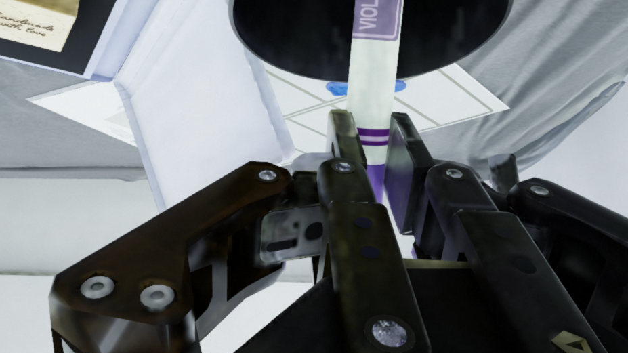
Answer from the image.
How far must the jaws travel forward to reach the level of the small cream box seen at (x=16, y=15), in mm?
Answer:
137 millimeters.
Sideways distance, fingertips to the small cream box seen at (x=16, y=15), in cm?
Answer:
Estimate: 17.6 centimeters to the left.
